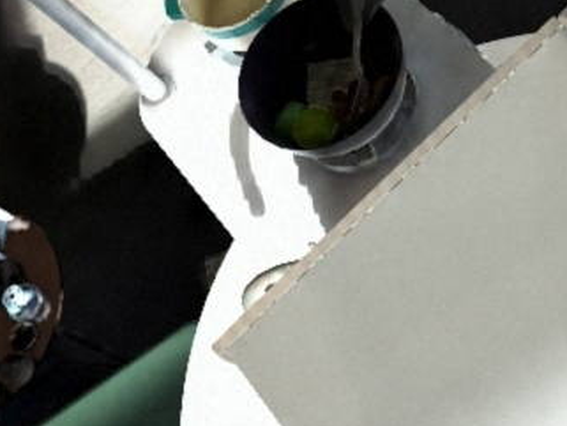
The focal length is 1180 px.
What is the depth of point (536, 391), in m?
0.618
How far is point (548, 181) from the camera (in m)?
0.668
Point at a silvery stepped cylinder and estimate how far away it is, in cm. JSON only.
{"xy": [15, 301], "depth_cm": 226.5}
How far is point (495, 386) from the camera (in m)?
0.628
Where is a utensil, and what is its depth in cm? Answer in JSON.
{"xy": [361, 101], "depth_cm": 109.1}
